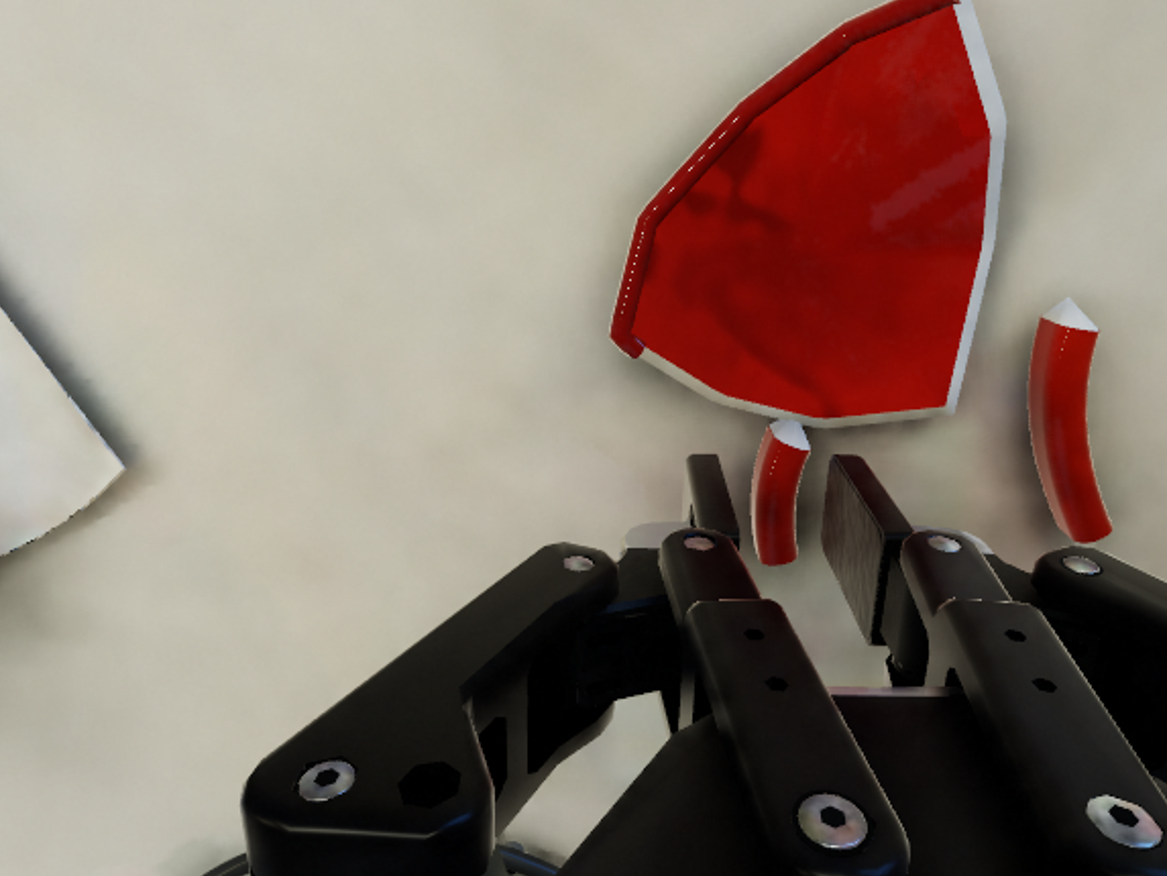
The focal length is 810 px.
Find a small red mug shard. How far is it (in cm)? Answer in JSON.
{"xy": [1082, 518], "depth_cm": 18.0}
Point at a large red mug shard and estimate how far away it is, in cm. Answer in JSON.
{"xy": [868, 229], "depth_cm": 16.7}
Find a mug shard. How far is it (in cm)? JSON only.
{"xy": [787, 457], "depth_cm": 17.4}
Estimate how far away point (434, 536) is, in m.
0.196
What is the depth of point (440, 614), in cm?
20.2
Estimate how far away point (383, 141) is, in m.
0.168
